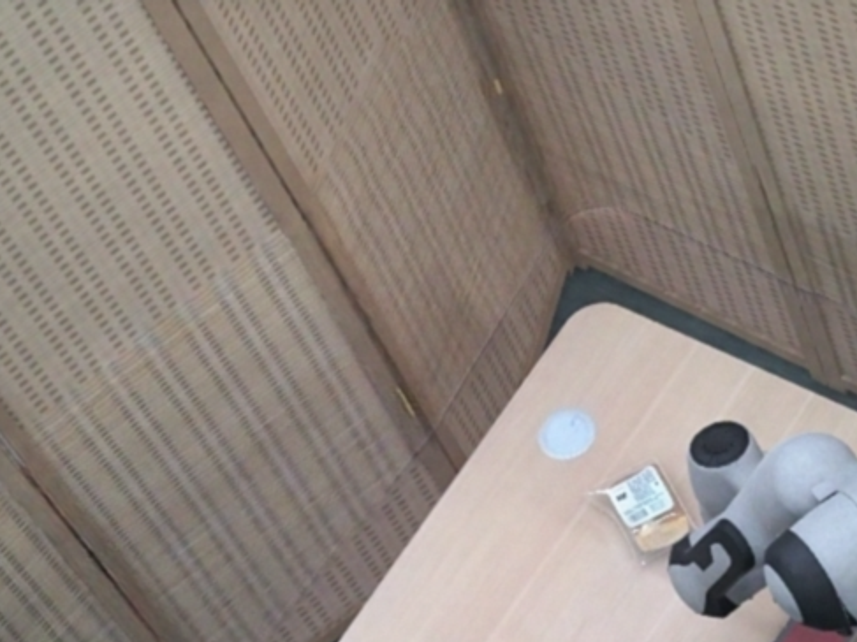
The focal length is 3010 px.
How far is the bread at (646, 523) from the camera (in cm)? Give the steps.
Real span ≈ 12.0 cm
Endpoints: (617, 474), (665, 553)
Span in the image = √((665 − 617)² + (553 − 474)²) = 92 px
Distance = focal length × real span ÷ span in the image = 3010 × 12.0 ÷ 92 = 392.6 cm
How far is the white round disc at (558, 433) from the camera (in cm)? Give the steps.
Real span ≈ 7.7 cm
Endpoints: (538, 433), (596, 433)
Span in the image = 596 − 538 = 58 px
Distance = focal length × real span ÷ span in the image = 3010 × 7.7 ÷ 58 = 399.6 cm
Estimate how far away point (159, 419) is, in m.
4.09
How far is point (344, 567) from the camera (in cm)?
457.0
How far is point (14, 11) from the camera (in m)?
3.47
